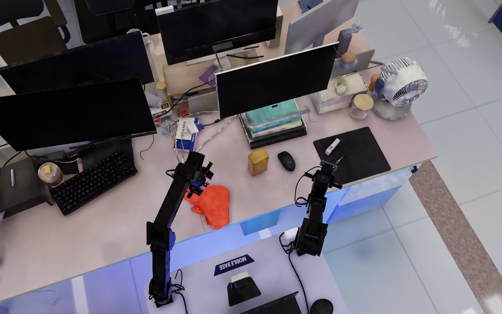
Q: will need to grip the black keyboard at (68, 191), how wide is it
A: 0.13 metres
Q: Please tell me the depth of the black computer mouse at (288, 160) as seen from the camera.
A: 1.91 metres
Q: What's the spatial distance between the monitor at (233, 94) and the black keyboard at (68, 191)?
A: 0.83 metres
